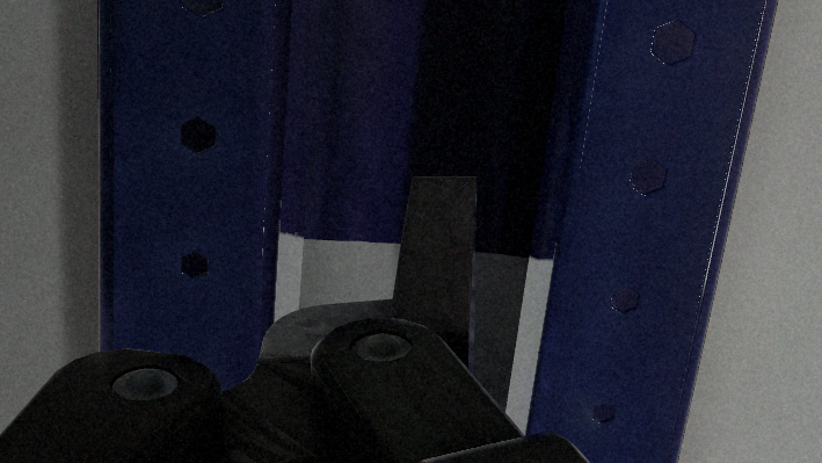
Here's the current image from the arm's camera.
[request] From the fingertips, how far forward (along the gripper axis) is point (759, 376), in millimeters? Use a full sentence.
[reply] The approach depth from the fingertips to point (759, 376) is about 121 millimeters.
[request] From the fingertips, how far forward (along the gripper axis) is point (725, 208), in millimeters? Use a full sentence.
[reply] The approach depth from the fingertips to point (725, 208) is about 95 millimeters.
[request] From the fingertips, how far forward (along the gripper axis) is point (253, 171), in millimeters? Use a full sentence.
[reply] The approach depth from the fingertips to point (253, 171) is about 46 millimeters.
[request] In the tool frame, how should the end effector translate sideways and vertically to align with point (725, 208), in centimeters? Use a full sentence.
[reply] The alignment correction needed for point (725, 208) in the gripper's own frame is 1.8 centimeters right and 3.8 centimeters down.
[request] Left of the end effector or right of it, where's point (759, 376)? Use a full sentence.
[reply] To grasp point (759, 376), the jaws have to slide right.
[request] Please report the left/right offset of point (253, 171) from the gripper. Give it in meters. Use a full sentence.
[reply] The arm's lateral step to align the jaws with point (253, 171) is 0.063 meters left.
